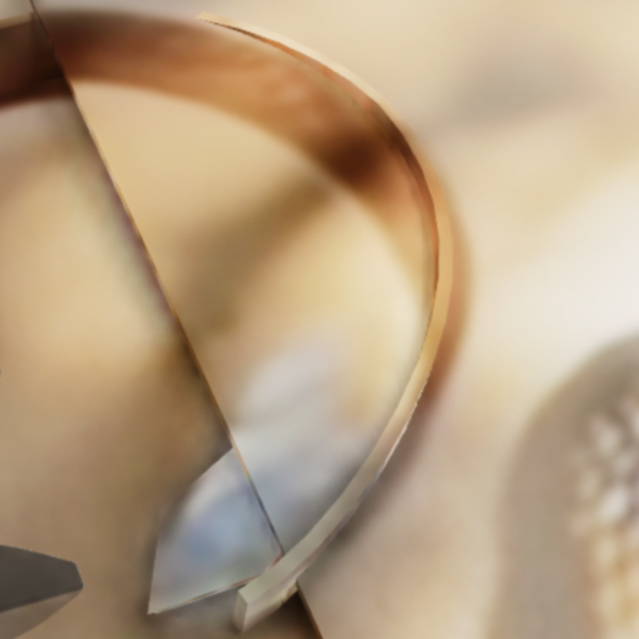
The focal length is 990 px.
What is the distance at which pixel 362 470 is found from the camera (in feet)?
0.603

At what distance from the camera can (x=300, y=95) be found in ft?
0.779

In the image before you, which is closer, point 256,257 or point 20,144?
point 256,257

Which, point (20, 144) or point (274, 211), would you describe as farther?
point (20, 144)

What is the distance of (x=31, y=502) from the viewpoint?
0.629ft

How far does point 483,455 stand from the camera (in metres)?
0.196

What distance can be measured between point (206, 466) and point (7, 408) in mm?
42

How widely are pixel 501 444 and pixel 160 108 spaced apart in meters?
0.106

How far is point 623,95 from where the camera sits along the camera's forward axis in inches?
10.24

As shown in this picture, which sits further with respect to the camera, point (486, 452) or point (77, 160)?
point (77, 160)

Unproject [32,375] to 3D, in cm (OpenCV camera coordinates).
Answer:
(-5.9, 1.2, 20.7)

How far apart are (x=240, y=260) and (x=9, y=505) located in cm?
6.7

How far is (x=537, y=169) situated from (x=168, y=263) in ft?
0.308

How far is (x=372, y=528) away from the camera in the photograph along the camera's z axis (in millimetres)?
185

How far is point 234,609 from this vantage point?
183 millimetres

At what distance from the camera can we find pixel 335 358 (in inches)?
7.93

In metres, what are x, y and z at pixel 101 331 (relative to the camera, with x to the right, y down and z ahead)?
(-0.046, 0.003, 0.214)

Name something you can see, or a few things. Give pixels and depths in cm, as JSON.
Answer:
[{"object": "thin curved strip", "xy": [253, 603], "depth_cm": 17.0}]
